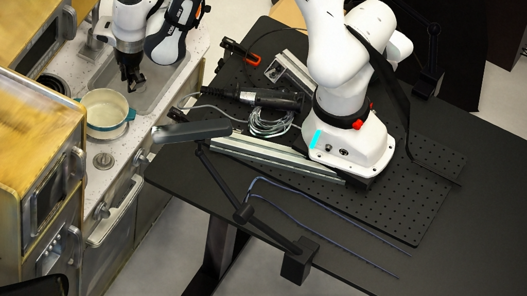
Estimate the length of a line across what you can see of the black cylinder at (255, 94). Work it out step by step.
Actual size ≈ 25.6 cm
Edges: (201, 85), (303, 103)
Size in the image = √((303 − 201)² + (103 − 85)²) = 104 px
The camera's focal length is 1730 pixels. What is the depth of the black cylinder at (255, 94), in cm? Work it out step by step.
Distance = focal length × actual size ÷ size in the image = 1730 × 25.6 ÷ 104 = 425.8 cm
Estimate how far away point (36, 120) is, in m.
3.802
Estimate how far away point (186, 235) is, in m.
4.870
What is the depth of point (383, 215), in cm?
403.3
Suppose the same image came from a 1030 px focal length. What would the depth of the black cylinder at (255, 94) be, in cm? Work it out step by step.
Distance = focal length × actual size ÷ size in the image = 1030 × 25.6 ÷ 104 = 253.5 cm
